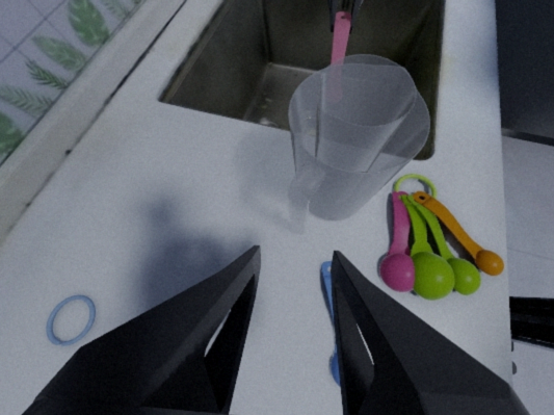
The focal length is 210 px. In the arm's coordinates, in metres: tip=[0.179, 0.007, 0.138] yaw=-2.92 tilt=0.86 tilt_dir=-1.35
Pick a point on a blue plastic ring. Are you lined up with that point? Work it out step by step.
Blue plastic ring: at (51, 334)
Where the gripper would land if lowered straight down: (296, 272)
Offset right in the picture ~ -0.231 m
Offset up in the picture ~ -0.073 m
Picture right, in the arm's axes = (cos(yaw), sin(yaw)) = (cos(-2.92), sin(-2.92)) = (-0.976, -0.220)
Picture up, in the arm's axes = (-sin(yaw), cos(yaw)) = (0.220, -0.976)
Move = offset right * picture right + offset up * picture up = -0.231 * (-0.976, -0.220) + (-0.073) * (0.220, -0.976) = (0.209, 0.122) m
Goal = tip + move = (0.179, 0.007) + (0.209, 0.122) = (0.388, 0.129) m
Distance to move = sqrt(0.209**2 + 0.122**2) = 0.242 m
Lined up (within 0.02 m)? 0.242 >= 0.02, so no
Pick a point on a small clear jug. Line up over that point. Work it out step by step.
Small clear jug: at (344, 106)
Where the gripper would land if lowered straight down: (296, 272)
Offset right in the picture ~ 0.032 m
Offset up in the picture ~ 0.123 m
Picture right, in the arm's axes = (cos(yaw), sin(yaw)) = (cos(-2.92), sin(-2.92)) = (-0.976, -0.220)
Picture up, in the arm's axes = (-sin(yaw), cos(yaw)) = (0.220, -0.976)
Move = offset right * picture right + offset up * picture up = 0.032 * (-0.976, -0.220) + 0.123 * (0.220, -0.976) = (-0.004, -0.127) m
Goal = tip + move = (0.179, 0.007) + (-0.004, -0.127) = (0.175, -0.120) m
Distance to move = sqrt((-0.004)**2 + (-0.127)**2) = 0.127 m
Lined up before moving (within 0.02 m)? 0.127 >= 0.02, so no
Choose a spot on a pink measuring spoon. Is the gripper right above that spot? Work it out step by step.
Pink measuring spoon: at (337, 43)
Where the gripper would land if lowered straight down: (296, 272)
Offset right in the picture ~ 0.031 m
Offset up in the picture ~ 0.238 m
Picture right, in the arm's axes = (cos(yaw), sin(yaw)) = (cos(-2.92), sin(-2.92)) = (-0.976, -0.220)
Picture up, in the arm's axes = (-sin(yaw), cos(yaw)) = (0.220, -0.976)
Move = offset right * picture right + offset up * picture up = 0.031 * (-0.976, -0.220) + 0.238 * (0.220, -0.976) = (0.022, -0.239) m
Goal = tip + move = (0.179, 0.007) + (0.022, -0.239) = (0.201, -0.232) m
Distance to move = sqrt(0.022**2 + (-0.239)**2) = 0.240 m
Lined up (within 0.02 m)? 0.240 >= 0.02, so no
